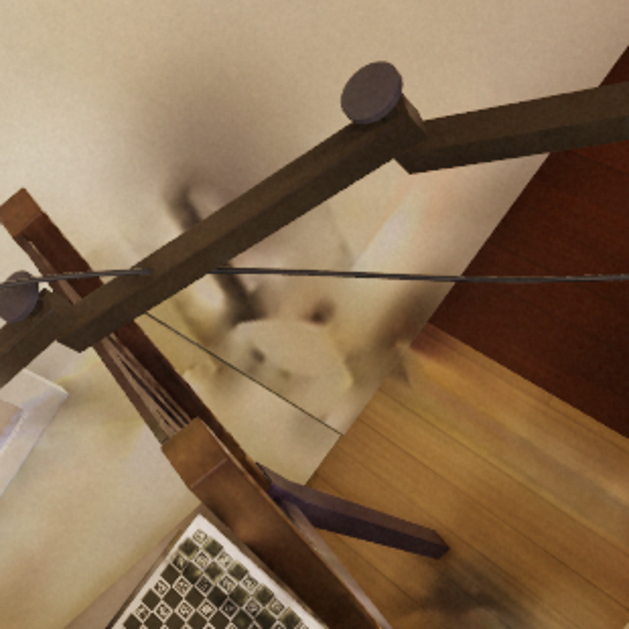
the spot at pixel x=37, y=216 range from camera:
3 ft
viewer distance to the spot at pixel x=477, y=236:
6 ft
camera-to-spot at pixel x=396, y=128 distance:
2 ft
estimated depth of the spot at pixel x=571, y=262:
5 ft
distance camera to the spot at pixel x=155, y=82:
4 ft
closest between the spot at pixel x=431, y=487 and the spot at pixel x=321, y=15:
the spot at pixel x=321, y=15
